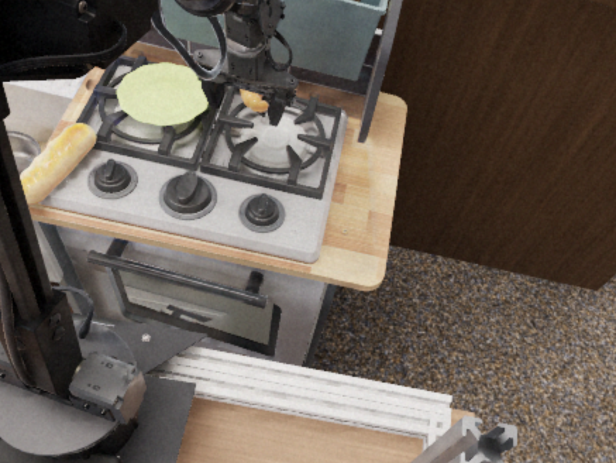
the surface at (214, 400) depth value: 53 centimetres.
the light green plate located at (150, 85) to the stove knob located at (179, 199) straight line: 16 centimetres.
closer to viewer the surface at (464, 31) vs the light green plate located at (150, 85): The light green plate located at (150, 85).
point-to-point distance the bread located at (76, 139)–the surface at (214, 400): 30 centimetres.
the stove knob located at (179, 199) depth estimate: 61 centimetres.
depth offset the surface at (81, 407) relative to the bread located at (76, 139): -22 centimetres.
